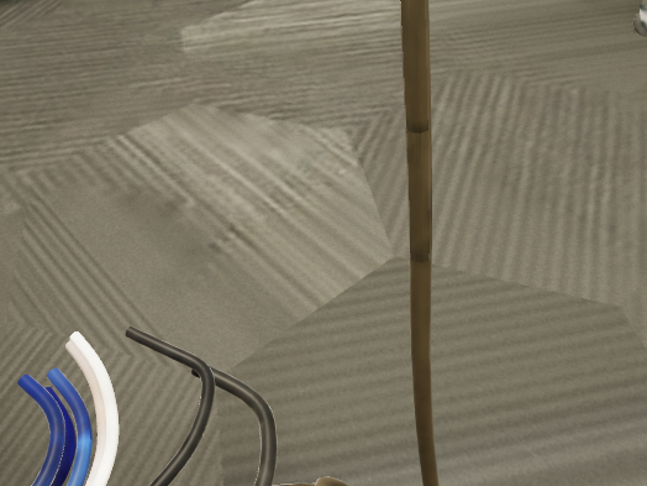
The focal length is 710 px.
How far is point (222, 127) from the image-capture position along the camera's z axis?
1459 mm

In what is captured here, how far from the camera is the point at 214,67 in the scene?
163.2 cm

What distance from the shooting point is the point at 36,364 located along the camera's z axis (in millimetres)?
1054

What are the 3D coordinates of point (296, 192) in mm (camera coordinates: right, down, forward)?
(-50, -95, 1308)

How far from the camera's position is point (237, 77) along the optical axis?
5.244 ft

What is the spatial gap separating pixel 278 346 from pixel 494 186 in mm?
522

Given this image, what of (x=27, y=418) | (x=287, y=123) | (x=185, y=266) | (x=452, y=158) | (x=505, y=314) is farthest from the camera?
(x=287, y=123)

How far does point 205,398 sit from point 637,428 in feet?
2.209

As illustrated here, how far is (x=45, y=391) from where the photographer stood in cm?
48.7

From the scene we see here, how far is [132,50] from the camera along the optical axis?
170.0cm

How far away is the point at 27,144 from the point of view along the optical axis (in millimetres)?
1440

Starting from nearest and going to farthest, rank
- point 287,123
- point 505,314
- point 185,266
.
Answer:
point 505,314
point 185,266
point 287,123

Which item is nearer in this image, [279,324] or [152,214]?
[279,324]

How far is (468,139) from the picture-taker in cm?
140.7

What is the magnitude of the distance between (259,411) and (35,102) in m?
1.192

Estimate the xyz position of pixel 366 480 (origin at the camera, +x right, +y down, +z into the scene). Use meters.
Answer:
(0.054, 0.297, 0.911)

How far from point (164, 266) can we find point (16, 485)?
0.394 metres

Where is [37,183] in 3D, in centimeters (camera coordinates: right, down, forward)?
(-54.4, -11.4, 134.9)

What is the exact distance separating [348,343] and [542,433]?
0.295 meters

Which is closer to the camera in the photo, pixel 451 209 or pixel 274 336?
pixel 274 336

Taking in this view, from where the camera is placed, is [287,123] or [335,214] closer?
[335,214]

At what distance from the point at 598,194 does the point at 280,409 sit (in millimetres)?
705

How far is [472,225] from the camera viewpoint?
1.230 metres
